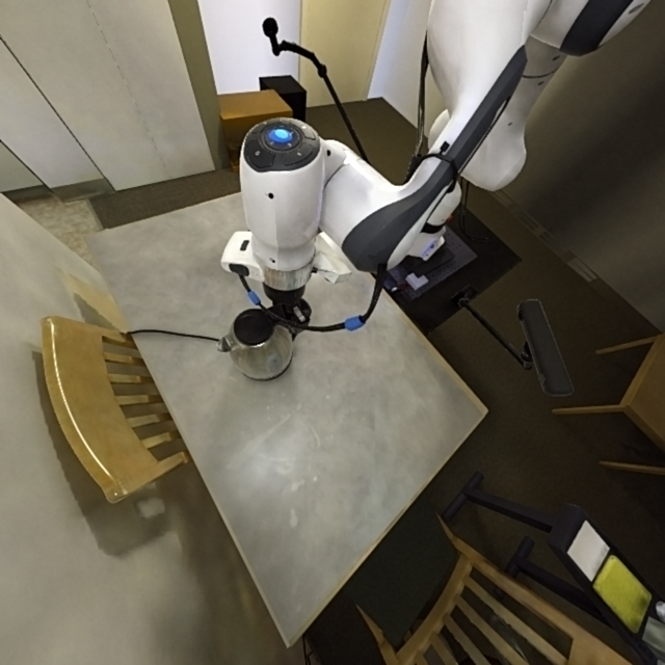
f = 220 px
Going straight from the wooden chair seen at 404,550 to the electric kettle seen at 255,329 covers ninety-three centimetres.
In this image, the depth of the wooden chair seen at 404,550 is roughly seventy-eight centimetres.
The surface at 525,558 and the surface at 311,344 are one hundred seventy centimetres apart.
